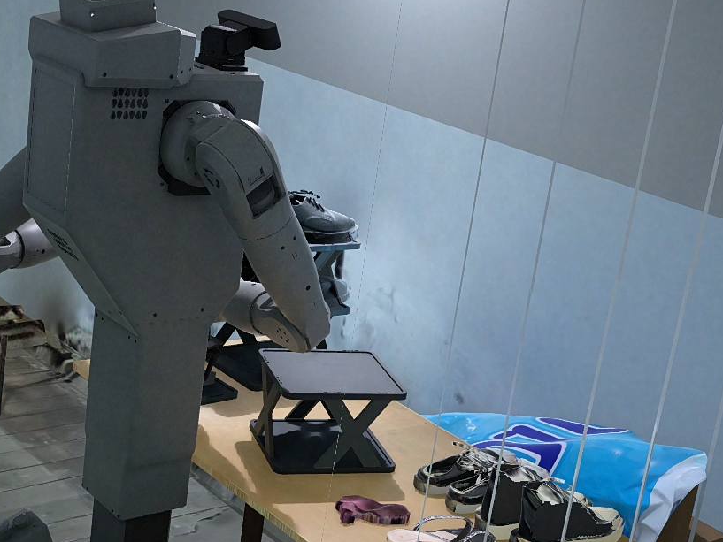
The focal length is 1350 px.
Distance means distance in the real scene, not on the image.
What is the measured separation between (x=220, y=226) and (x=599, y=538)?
944mm

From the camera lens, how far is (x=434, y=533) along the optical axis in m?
2.56

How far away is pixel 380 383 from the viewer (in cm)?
282.5

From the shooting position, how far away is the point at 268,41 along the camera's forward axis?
8.262 feet

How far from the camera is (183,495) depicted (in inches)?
107.50

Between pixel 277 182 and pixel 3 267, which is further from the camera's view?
pixel 3 267

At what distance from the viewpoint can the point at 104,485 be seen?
2.68m

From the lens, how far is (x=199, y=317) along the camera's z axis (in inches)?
102.50

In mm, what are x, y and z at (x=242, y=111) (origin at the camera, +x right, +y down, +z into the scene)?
(-222, -296, 2517)

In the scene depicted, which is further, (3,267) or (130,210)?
(3,267)

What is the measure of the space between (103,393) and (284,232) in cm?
53.0

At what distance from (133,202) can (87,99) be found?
0.706ft

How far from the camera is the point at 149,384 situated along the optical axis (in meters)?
2.58

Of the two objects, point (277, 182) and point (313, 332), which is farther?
point (313, 332)

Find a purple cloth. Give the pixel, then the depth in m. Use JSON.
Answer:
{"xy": [349, 515], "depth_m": 2.583}

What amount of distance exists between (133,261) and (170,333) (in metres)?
0.18

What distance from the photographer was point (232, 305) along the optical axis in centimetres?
278.8

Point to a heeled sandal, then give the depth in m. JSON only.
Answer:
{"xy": [442, 535], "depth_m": 2.563}

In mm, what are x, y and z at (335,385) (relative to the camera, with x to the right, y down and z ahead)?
(-53, 236, 2776)
